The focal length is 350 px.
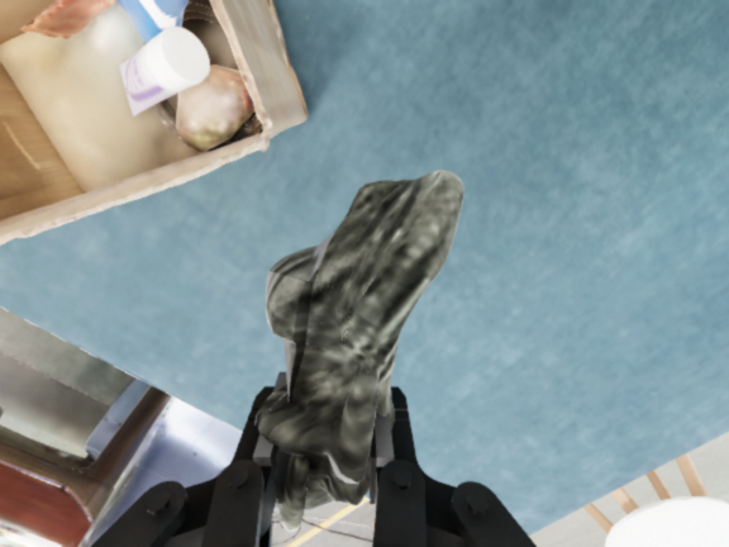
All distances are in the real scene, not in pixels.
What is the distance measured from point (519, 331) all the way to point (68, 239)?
494 mm

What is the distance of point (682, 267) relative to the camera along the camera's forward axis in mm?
371

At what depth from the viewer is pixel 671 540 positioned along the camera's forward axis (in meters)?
1.111

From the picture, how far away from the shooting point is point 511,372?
434 mm

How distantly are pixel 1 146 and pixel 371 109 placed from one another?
0.289 m

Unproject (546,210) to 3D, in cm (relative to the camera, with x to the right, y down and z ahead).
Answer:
(17.7, -6.1, 34.2)

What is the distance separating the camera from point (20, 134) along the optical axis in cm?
27.8

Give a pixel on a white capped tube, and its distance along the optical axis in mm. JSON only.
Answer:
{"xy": [149, 89], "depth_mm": 240}

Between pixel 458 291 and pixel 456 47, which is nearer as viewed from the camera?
pixel 456 47

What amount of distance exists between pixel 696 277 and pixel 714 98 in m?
0.181

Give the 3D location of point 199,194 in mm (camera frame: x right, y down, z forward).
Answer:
(-158, -76, 331)

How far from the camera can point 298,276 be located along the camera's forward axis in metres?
0.118

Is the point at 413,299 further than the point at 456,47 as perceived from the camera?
No

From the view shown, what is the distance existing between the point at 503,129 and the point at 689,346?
35.5 centimetres

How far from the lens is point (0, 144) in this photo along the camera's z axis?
0.261m

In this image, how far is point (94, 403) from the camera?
4.862 ft

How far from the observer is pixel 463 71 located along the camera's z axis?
0.947 ft

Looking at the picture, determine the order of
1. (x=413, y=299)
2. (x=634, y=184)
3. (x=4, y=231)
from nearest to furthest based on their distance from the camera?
(x=413, y=299) → (x=4, y=231) → (x=634, y=184)
